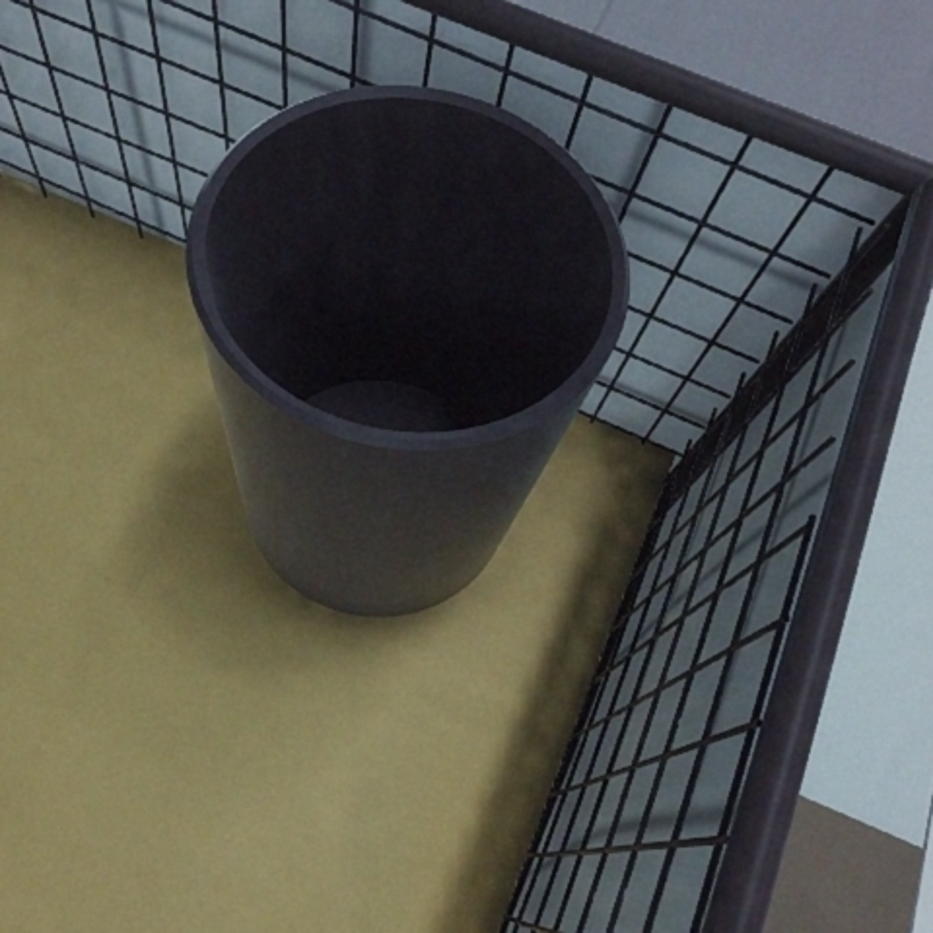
How long is the small dark cup please? Answer in cm.
Answer:
8.4 cm
I'm curious how wide the small dark cup is. Answer in cm.
Answer:
5.8 cm
